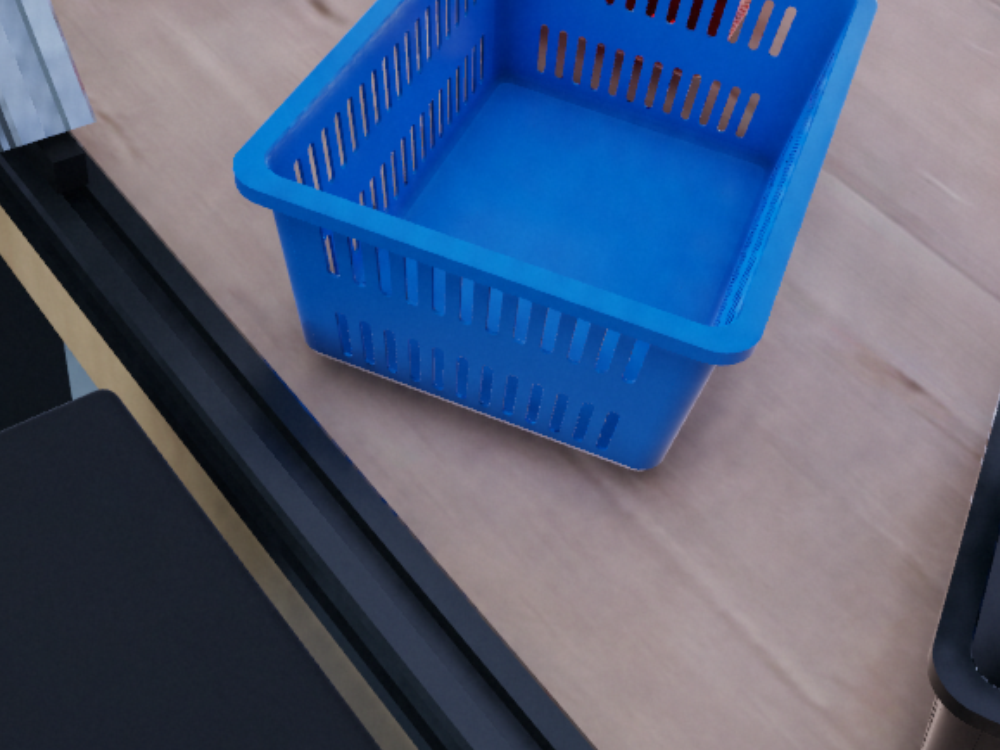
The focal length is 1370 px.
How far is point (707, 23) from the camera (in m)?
0.394
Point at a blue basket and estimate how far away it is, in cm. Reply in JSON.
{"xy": [543, 275], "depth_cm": 27.5}
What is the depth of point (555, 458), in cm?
32.2
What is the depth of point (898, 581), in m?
0.311
